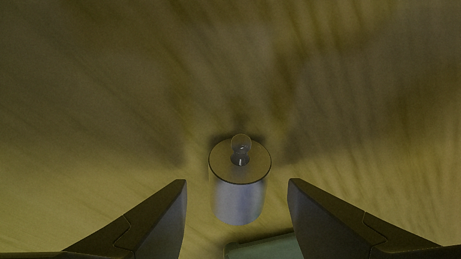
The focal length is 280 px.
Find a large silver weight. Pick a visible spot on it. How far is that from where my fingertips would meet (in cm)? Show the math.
Where the fingertips would meet: at (237, 191), depth ≈ 11.1 cm
Large silver weight: at (251, 172), depth ≈ 9.8 cm
Forward = object depth - fingertip depth = 9.8 - 11.1 = -1.3 cm
Right of the fingertips ≈ 0.4 cm
Down from the fingertips ≈ -0.9 cm
Straight-line distance = sqrt(forward^2 + right^2 + down^2) = sqrt((-1.3)^2 + 0.4^2 + (-0.9)^2) = 1.6 cm
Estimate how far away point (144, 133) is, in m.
0.11
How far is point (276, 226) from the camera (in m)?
0.16
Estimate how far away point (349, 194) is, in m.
0.14
